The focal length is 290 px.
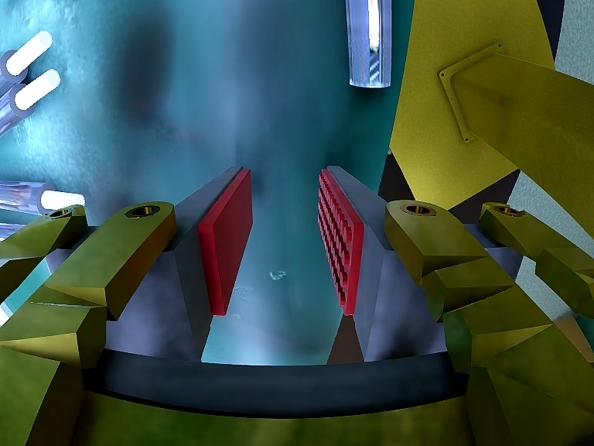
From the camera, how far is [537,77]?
12.08 inches

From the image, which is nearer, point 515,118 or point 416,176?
point 515,118

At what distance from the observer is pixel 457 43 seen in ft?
1.44

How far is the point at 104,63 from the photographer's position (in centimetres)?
8.1

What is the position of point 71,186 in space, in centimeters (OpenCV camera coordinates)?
(-10.8, -1.8, 11.0)

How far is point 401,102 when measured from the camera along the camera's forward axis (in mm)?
522

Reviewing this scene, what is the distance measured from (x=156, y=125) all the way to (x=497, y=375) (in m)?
0.12

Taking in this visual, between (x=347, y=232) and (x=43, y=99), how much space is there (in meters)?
0.13

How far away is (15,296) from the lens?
6.55 inches

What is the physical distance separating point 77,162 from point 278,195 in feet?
0.31

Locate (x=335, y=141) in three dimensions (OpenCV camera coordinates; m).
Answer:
(0.014, -0.030, 0.105)

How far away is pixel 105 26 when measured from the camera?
7.2 cm

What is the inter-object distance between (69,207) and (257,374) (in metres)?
0.05

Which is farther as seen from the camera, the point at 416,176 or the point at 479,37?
the point at 416,176

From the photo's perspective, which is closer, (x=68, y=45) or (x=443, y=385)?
(x=443, y=385)

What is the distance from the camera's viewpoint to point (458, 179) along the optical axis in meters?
0.63

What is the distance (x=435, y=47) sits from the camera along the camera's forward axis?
450 millimetres
